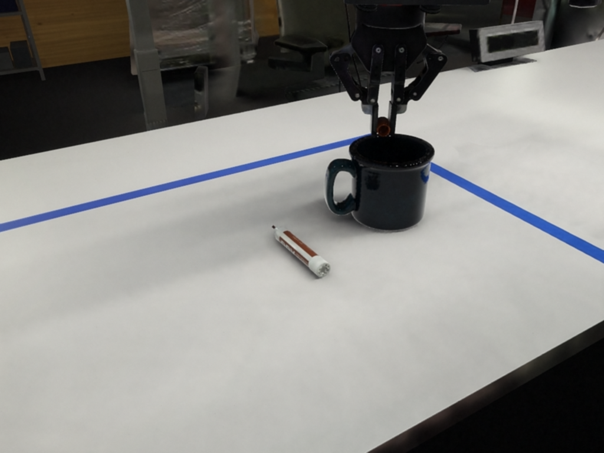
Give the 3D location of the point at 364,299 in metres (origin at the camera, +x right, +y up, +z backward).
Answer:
(0.064, -0.075, -0.526)

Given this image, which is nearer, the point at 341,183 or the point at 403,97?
the point at 403,97

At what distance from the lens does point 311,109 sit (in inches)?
41.30

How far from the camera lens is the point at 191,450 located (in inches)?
15.04

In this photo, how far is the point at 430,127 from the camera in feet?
3.096

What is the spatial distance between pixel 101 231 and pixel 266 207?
0.215 m

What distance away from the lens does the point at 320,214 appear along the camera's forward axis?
67.7cm

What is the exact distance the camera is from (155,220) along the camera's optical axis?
2.218 feet

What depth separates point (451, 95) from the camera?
3.611 feet

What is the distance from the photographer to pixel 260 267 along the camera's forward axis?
1.901 feet

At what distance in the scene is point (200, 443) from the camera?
1.268 ft

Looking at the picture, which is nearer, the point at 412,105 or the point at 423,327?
the point at 423,327

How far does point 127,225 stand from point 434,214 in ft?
1.315

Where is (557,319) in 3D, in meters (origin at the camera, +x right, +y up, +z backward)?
(0.246, -0.089, -0.493)

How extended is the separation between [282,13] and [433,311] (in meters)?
1.630

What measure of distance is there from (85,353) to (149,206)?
0.923 feet

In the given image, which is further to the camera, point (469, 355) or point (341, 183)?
point (341, 183)
